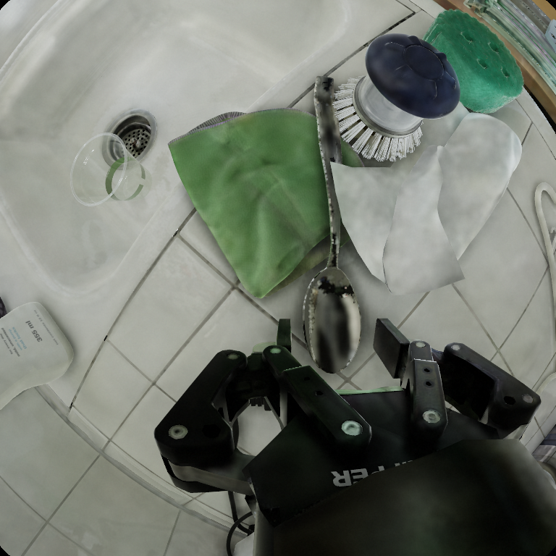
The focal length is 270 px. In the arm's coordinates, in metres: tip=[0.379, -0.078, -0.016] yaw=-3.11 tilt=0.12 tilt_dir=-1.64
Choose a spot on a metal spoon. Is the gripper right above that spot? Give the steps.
Metal spoon: at (334, 318)
Where the gripper would land: (329, 324)
Gap right in the picture ≈ 0.004 m
Gap up in the picture ≈ 0.004 m
Picture right, in the arm's axes = (cos(yaw), sin(yaw)) = (cos(-3.11), sin(-3.11)) = (-1.000, -0.032)
Picture up, in the arm's axes = (-sin(yaw), cos(yaw)) = (0.032, -1.000)
Move = gap right × picture right + gap up × picture up = 0.004 × (-1.000, -0.032) + 0.004 × (0.032, -1.000) = (-0.004, -0.004) m
New position = tip + move = (0.379, -0.078) + (-0.004, -0.004) = (0.375, -0.082) m
Length of the move = √((-0.004)² + (-0.004)²) = 0.006 m
Lined up (within 0.02 m)? 0.006 < 0.02, so yes
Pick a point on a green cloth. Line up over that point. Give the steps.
Green cloth: at (273, 226)
Where the gripper would land: (329, 324)
Gap right in the picture ≈ -0.038 m
Gap up in the picture ≈ 0.066 m
Picture right, in the arm's axes = (cos(yaw), sin(yaw)) = (cos(-3.11), sin(-3.11)) = (-1.000, -0.032)
Picture up, in the arm's axes = (-sin(yaw), cos(yaw)) = (0.032, -1.000)
Move = gap right × picture right + gap up × picture up = -0.038 × (-1.000, -0.032) + 0.066 × (0.032, -1.000) = (0.040, -0.065) m
New position = tip + move = (0.379, -0.078) + (0.040, -0.065) = (0.419, -0.143) m
Length of the move = √(0.040² + (-0.065)²) = 0.076 m
Lined up before moving (within 0.02 m)? 0.076 ≥ 0.02, so no
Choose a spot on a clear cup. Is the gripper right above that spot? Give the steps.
Clear cup: at (102, 179)
Where the gripper would land: (329, 324)
Gap right in the picture ≈ -0.293 m
Gap up in the picture ≈ 0.157 m
Picture right, in the arm's axes = (cos(yaw), sin(yaw)) = (cos(-3.11), sin(-3.11)) = (-1.000, -0.032)
Picture up, in the arm's axes = (-sin(yaw), cos(yaw)) = (0.032, -1.000)
Move = gap right × picture right + gap up × picture up = -0.293 × (-1.000, -0.032) + 0.157 × (0.032, -1.000) = (0.298, -0.148) m
New position = tip + move = (0.379, -0.078) + (0.298, -0.148) = (0.677, -0.226) m
Length of the move = √(0.298² + (-0.148)²) = 0.333 m
Lined up (within 0.02 m)? 0.333 ≥ 0.02, so no
